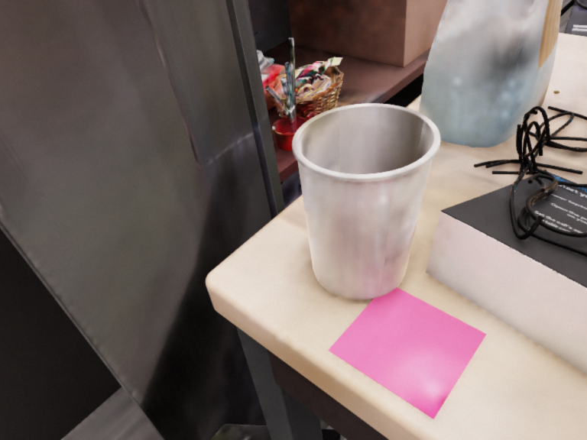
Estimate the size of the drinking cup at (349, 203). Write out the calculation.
Actual span: about 14.1 cm
Opposite edges: (326, 289), (376, 103)
Span in pixels = sqrt((376 - 326)^2 + (289 - 103)^2) = 193 px
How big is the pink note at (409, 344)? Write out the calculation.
Actual span: about 7.6 cm
Opposite edges: (360, 314), (460, 376)
Span in pixels = sqrt((460 - 360)^2 + (376 - 314)^2) = 118 px
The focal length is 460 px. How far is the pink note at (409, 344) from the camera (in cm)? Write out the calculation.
Distance = focal length * actual span / span in pixels = 460 * 7.6 / 118 = 29.6 cm
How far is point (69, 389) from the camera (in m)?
1.32
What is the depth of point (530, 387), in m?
0.28
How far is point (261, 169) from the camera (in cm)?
80.1
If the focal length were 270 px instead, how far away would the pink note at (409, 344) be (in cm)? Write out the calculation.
Distance = focal length * actual span / span in pixels = 270 * 7.6 / 118 = 17.4 cm
